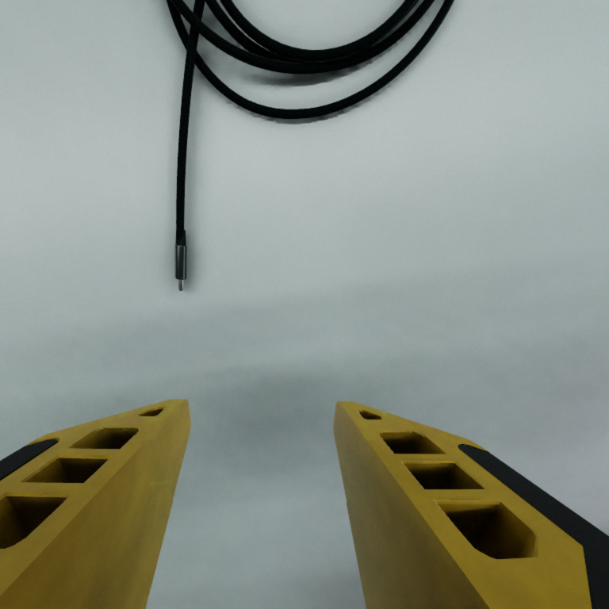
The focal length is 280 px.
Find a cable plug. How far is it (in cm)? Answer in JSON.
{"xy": [178, 258], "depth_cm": 15.2}
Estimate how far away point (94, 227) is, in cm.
15.8
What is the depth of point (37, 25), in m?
0.135
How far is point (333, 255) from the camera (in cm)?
16.5
